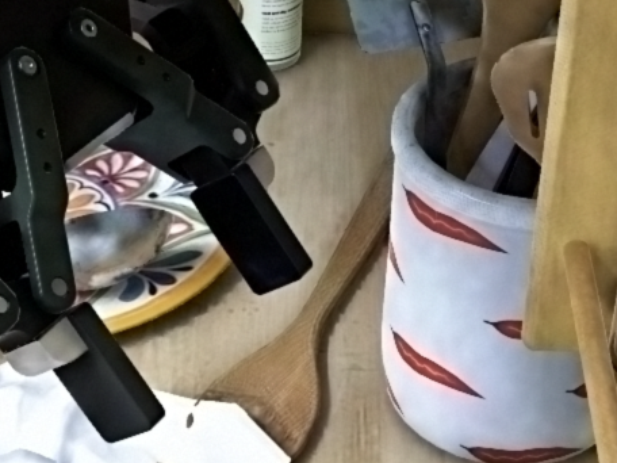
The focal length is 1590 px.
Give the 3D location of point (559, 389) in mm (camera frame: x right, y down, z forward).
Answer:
(126, 80, 812)

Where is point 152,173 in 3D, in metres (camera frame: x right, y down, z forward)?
(-0.103, -0.038, 1.043)

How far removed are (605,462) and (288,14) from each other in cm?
67.0

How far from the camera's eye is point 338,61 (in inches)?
46.19

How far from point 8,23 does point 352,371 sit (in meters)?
0.524

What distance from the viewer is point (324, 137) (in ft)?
3.593

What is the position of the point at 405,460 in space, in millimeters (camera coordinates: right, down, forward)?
(52, 123, 853)

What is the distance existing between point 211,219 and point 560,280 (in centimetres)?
19.7

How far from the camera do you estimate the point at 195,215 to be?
3.278 feet

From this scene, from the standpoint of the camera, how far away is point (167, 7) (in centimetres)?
46.1

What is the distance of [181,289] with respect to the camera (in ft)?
3.069

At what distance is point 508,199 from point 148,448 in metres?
0.247

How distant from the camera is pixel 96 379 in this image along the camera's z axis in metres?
0.408

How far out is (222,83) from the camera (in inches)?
18.95

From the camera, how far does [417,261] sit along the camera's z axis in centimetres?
79.8

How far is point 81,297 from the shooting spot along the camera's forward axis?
93.6 centimetres

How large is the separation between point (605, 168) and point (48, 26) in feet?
0.800
